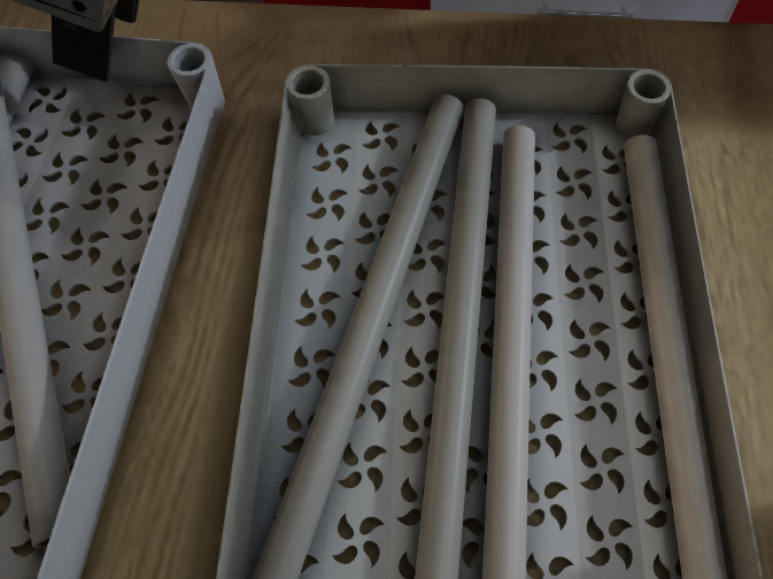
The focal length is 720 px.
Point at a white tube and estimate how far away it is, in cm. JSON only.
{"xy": [299, 493], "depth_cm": 28.7}
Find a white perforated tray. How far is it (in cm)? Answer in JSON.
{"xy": [168, 82], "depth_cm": 40.4}
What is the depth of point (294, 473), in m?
0.29
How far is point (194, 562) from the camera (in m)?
0.29
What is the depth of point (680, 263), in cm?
34.3
